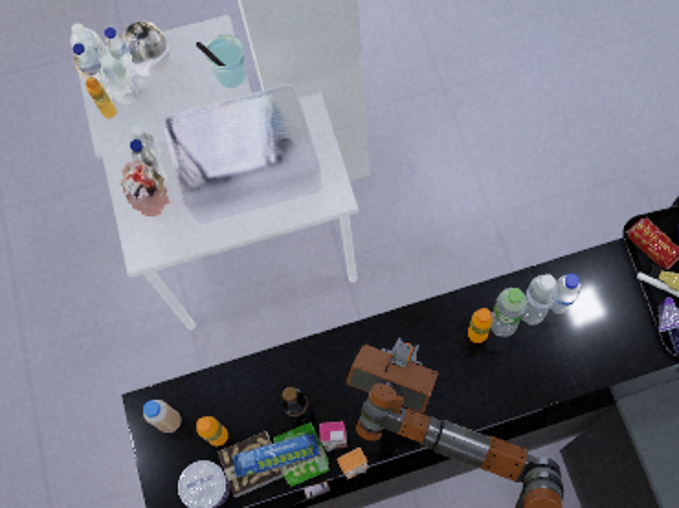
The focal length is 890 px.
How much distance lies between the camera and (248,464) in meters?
1.88

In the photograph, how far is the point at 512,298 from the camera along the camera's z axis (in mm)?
1797

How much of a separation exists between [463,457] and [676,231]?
883 mm

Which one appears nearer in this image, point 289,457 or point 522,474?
point 522,474

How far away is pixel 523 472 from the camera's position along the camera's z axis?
1.52 m

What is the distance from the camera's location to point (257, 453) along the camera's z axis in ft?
6.18

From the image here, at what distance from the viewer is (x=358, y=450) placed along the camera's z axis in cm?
182.5

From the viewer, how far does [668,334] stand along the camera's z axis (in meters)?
1.98

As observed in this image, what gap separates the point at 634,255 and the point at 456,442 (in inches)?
31.13

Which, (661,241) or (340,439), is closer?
(340,439)

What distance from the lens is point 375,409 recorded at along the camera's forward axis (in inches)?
59.82

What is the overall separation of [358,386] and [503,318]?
372 millimetres

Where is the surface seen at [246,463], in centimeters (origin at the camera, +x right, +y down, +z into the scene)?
(-19.2, 43.6, 187.7)

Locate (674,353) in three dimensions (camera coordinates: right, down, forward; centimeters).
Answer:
(74.9, 22.2, 195.6)

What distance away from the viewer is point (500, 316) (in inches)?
73.71

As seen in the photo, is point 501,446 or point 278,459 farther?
point 278,459

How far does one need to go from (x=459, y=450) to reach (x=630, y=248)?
797 millimetres
